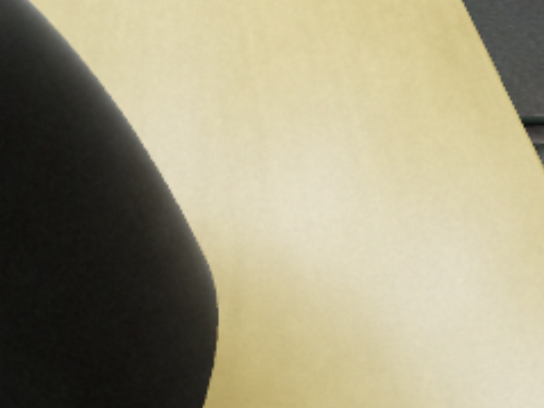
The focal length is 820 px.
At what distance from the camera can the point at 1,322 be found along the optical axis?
6.5 centimetres

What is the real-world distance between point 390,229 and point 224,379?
0.054 meters

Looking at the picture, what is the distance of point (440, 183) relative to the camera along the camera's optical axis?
198mm

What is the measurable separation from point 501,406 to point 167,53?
138 mm

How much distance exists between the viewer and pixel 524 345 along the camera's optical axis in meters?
0.163

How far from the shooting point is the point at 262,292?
0.567 feet

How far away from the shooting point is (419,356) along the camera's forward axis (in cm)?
16.1

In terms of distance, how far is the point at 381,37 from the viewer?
0.806 ft

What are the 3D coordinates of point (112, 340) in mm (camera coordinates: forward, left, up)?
(75, 14, -12)

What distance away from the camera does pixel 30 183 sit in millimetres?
73

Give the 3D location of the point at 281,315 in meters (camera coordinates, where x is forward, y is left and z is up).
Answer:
(0.168, -0.002, -0.023)

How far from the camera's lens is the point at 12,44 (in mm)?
84

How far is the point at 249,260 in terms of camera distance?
17.9cm

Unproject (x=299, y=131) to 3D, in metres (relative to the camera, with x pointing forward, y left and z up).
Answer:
(0.212, -0.007, 0.019)
